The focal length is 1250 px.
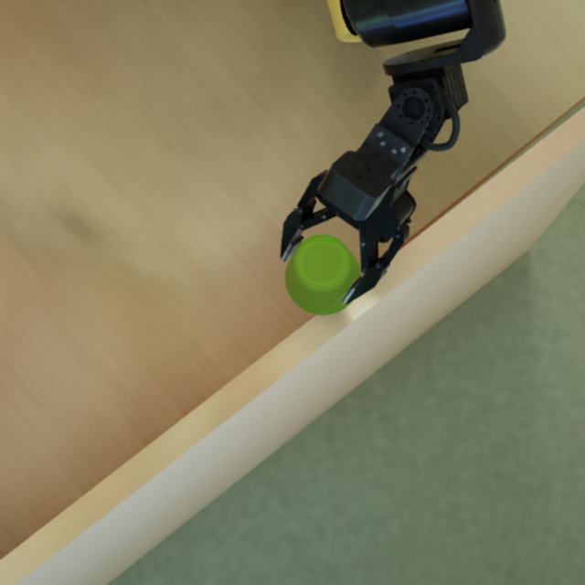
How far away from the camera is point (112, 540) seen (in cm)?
149.3

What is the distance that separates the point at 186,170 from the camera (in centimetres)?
137.9

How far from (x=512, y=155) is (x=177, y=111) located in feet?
1.23

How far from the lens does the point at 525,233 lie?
5.948ft

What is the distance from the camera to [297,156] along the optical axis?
1.39m

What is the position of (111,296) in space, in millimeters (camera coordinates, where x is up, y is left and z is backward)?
(-4, 195, -1348)

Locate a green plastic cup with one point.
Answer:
(337, 270)

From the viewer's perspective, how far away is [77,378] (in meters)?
1.33

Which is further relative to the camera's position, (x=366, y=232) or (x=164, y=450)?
(x=164, y=450)

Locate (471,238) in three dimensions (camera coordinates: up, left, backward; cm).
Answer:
(6.0, -19.7, -137.7)

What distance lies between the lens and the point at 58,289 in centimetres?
134.9

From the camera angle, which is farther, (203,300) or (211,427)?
(203,300)

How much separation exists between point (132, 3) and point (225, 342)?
1.328ft

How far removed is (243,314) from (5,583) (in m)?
0.37

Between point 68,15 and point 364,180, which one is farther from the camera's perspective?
point 68,15

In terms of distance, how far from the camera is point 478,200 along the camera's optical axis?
1317 mm

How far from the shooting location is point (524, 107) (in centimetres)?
140.2

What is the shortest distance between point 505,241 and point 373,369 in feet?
1.36
